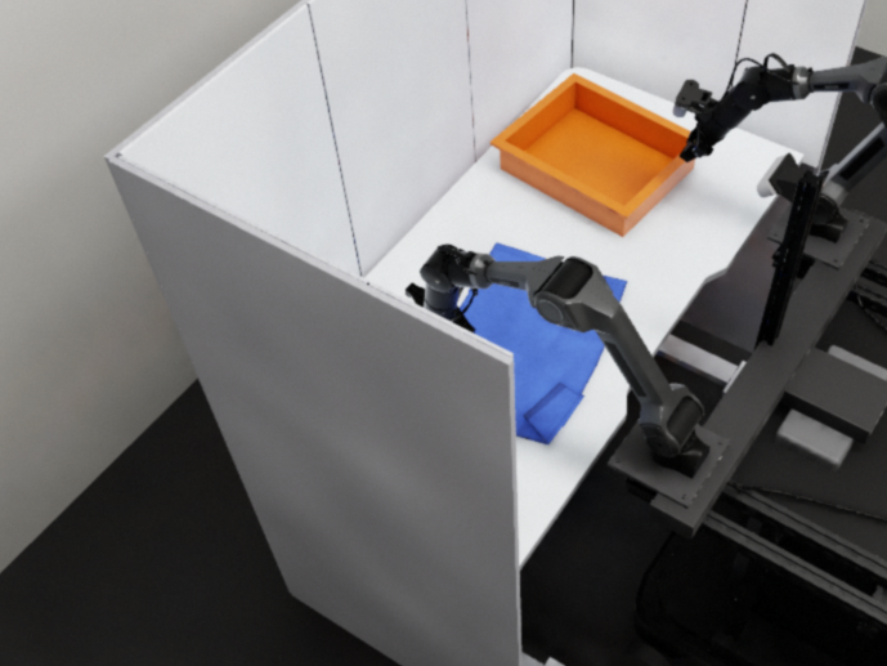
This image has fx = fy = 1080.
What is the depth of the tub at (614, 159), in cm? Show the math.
True size ~ 35.3 cm
Edges: (526, 111), (669, 191)
Size in the image = sqrt((669 - 526)**2 + (191 - 111)**2) = 164 px
Depth = focal length * true size / size in the image = 1080 * 35.3 / 164 = 232.5 cm
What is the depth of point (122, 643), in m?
2.444
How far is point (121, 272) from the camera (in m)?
2.456
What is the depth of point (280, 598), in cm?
250.8
